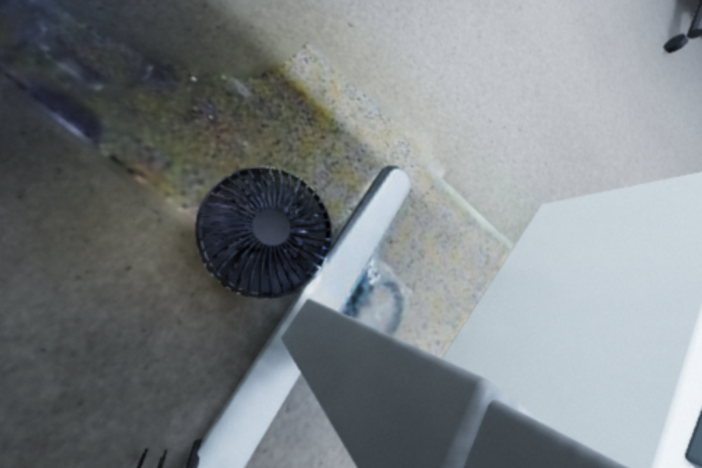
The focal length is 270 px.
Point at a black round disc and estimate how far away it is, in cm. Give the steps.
Position in the image: (276, 231)
Edge pixels: (196, 243), (329, 221)
Size in the image = sqrt((329 - 196)**2 + (243 - 221)**2) = 135 px
Actual size ~ 20.2 cm
Distance = focal length * actual size / size in the image = 270 * 20.2 / 135 = 40.4 cm
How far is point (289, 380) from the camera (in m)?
0.439
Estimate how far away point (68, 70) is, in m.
0.429
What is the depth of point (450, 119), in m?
0.667
